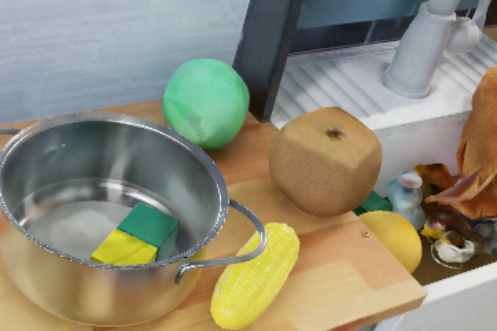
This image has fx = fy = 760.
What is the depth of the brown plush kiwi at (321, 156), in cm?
53.2
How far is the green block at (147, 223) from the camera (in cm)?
47.9
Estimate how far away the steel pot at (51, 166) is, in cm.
44.7
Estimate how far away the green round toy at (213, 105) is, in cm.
55.4
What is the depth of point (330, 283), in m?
0.495
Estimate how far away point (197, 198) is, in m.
0.482
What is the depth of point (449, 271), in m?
0.661
